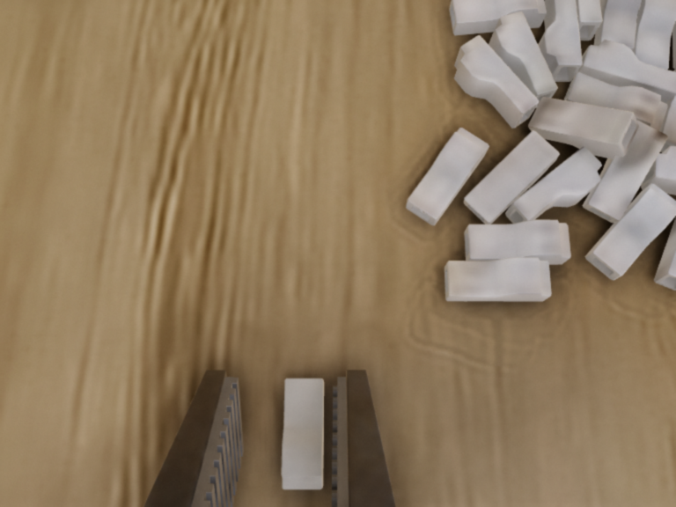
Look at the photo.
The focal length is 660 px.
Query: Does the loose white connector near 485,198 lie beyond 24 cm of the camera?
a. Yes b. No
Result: b
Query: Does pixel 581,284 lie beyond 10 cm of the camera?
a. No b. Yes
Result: b
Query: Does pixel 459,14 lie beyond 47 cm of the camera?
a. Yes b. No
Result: b
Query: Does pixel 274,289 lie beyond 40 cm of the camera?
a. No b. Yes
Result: a
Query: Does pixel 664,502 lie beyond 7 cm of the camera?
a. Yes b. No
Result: a
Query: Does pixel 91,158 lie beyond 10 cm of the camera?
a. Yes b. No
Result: a
